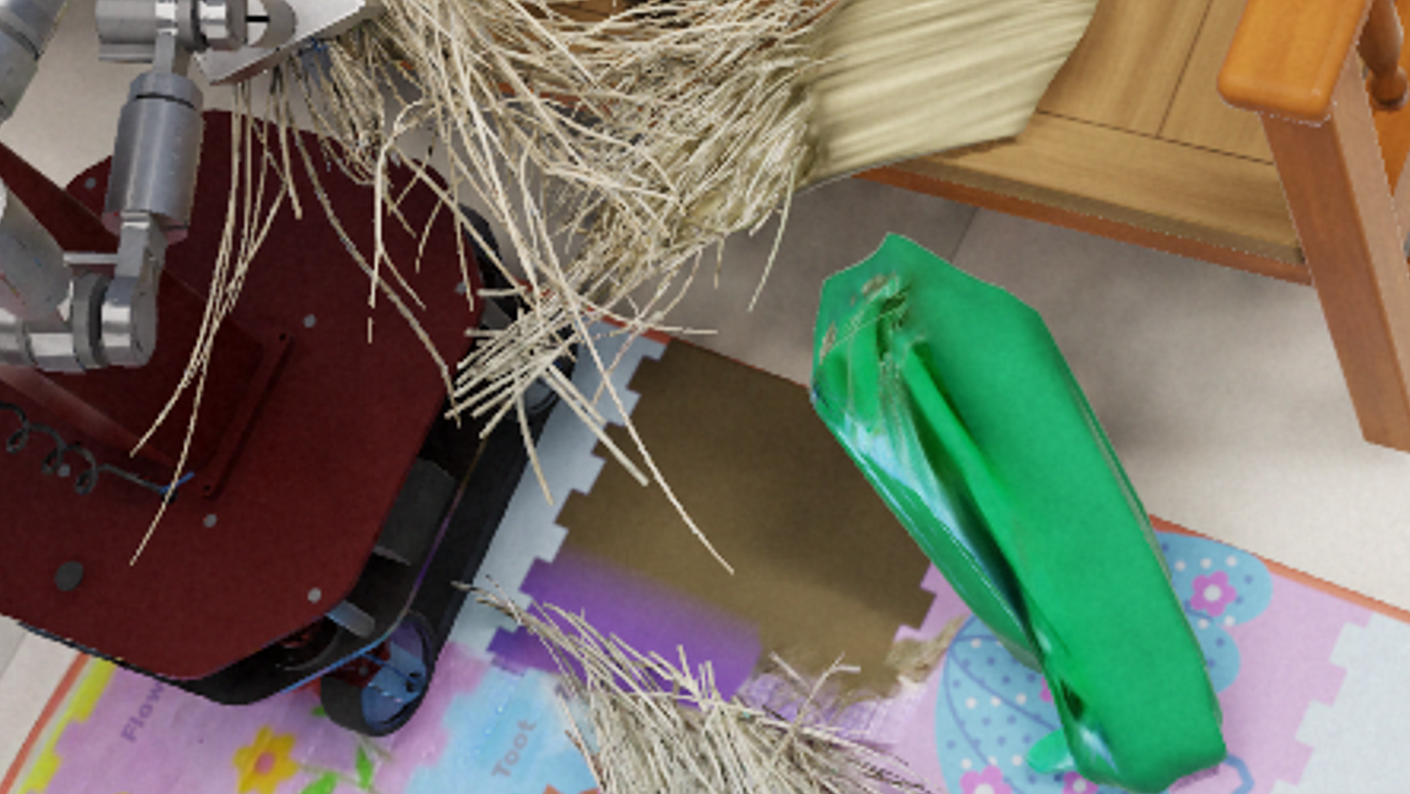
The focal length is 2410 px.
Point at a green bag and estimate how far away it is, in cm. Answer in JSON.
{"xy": [954, 465], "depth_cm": 211.8}
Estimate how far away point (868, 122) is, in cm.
202.2
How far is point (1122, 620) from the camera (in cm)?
213.5
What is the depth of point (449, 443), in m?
2.29
